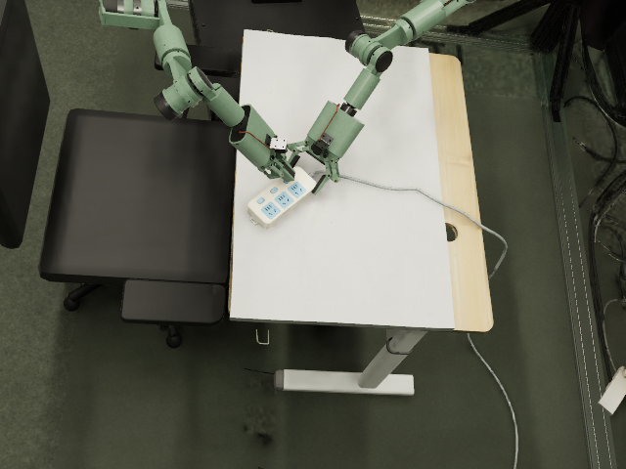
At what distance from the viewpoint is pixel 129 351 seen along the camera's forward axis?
2054 millimetres

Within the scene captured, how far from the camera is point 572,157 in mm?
2667

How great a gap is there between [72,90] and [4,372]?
994 millimetres

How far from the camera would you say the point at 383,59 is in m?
1.54

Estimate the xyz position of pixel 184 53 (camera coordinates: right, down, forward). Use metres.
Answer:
(-0.260, -0.366, 1.427)

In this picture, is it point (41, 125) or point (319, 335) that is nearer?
point (41, 125)

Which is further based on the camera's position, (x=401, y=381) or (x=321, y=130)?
(x=401, y=381)

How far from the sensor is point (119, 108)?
242.5 centimetres

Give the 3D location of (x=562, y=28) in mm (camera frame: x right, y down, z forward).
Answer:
(942, -776, 2665)

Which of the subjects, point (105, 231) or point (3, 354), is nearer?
point (105, 231)

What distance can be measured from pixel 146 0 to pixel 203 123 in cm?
46.4

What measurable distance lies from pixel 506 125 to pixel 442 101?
90.6 centimetres

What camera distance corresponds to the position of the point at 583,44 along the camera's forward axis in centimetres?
293.7

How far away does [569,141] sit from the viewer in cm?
270.2

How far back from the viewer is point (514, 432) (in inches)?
84.21

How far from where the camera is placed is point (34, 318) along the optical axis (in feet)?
6.73

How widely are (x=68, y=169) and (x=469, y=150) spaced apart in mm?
1020

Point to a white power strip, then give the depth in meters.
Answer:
[281, 192], 1.602 meters
